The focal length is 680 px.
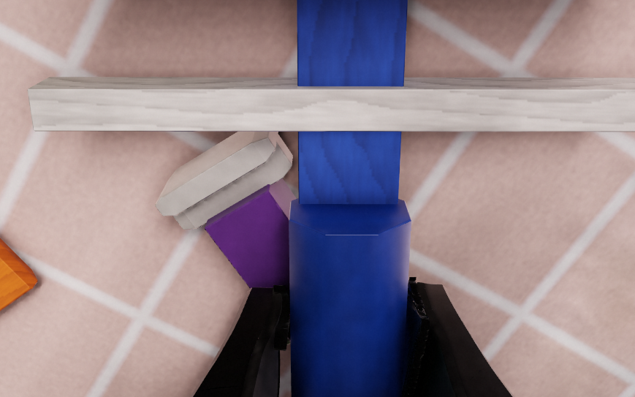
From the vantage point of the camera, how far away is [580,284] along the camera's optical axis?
0.17 meters

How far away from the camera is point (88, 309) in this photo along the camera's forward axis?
6.62 inches

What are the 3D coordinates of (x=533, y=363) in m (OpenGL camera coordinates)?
(0.055, -0.042, -0.175)

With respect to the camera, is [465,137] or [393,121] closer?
[393,121]

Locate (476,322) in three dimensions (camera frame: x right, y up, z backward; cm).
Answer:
(4.0, -3.1, -17.0)

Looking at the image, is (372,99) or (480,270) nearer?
(372,99)

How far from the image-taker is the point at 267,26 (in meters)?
0.14

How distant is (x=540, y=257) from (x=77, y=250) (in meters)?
0.11

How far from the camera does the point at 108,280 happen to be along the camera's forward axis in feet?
0.54

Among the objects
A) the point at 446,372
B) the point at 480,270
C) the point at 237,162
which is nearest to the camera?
the point at 446,372

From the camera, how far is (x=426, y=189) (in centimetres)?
15.6

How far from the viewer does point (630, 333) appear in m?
0.17

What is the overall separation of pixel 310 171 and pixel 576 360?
0.10 m

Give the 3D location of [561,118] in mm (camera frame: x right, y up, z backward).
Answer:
(41, 13, -115)

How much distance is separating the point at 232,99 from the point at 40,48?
0.179 feet

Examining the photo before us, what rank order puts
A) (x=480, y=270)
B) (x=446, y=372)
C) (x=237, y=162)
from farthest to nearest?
(x=480, y=270), (x=237, y=162), (x=446, y=372)

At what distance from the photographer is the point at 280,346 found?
0.377 feet

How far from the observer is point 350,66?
0.11 m

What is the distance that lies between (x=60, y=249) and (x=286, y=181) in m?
0.06

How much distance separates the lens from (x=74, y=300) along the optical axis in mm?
167

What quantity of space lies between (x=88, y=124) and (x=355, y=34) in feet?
0.16
